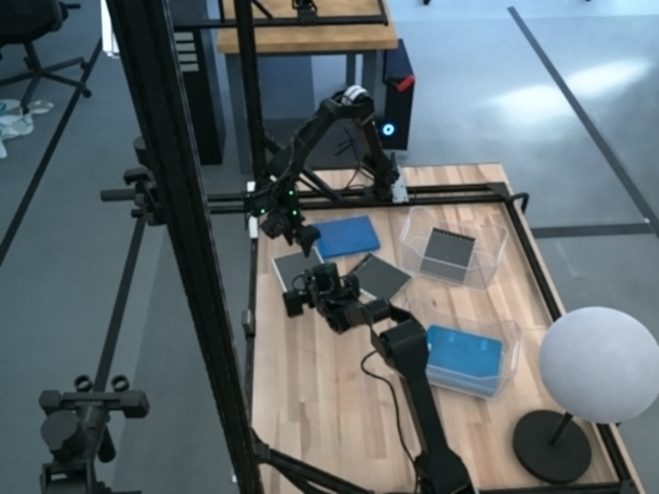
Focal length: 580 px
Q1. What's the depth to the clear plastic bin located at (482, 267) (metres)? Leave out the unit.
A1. 1.44

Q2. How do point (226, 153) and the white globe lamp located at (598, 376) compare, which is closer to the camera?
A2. white globe lamp located at (598, 376)

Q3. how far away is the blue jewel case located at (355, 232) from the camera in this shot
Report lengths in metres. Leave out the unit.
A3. 1.64

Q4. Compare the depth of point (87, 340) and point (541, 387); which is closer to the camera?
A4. point (541, 387)

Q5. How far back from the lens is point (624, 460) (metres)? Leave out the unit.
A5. 1.17

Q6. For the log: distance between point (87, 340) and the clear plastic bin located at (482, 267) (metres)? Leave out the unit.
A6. 1.63

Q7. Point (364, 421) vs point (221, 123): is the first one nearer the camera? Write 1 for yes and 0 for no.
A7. 1

